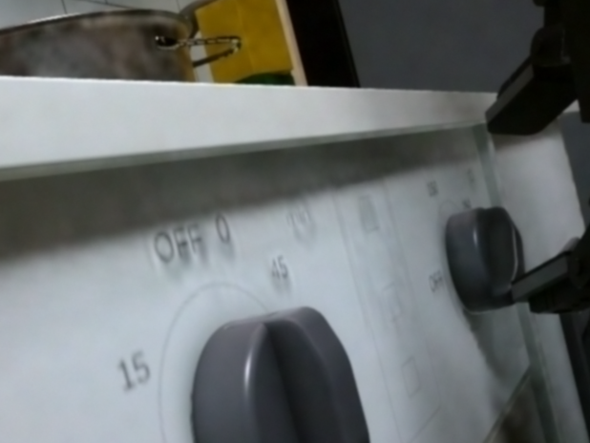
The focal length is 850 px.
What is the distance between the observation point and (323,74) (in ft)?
6.833

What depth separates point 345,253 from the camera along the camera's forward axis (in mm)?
226

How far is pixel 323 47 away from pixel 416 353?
1901mm

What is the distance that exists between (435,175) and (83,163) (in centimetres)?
21.0

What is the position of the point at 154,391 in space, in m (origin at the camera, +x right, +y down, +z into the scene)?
(-0.024, 0.029, 0.141)

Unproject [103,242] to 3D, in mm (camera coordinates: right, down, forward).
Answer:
(-31, 4, 139)

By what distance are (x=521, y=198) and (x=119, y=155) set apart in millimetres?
351

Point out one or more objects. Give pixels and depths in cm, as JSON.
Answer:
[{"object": "oven knob", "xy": [475, 272], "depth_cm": 30.2}]

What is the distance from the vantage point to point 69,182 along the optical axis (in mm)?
135

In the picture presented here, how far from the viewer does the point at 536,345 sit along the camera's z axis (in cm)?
38.9

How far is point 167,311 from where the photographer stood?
0.491 feet

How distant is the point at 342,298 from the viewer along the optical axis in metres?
0.218

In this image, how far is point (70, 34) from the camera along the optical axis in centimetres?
29.9

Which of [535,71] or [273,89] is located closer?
[273,89]

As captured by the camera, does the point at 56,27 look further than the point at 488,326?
No

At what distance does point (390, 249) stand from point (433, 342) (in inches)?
1.52

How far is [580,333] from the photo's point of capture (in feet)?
1.612

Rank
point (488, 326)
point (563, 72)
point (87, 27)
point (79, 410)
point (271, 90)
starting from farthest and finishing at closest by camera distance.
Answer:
point (488, 326) → point (87, 27) → point (563, 72) → point (271, 90) → point (79, 410)
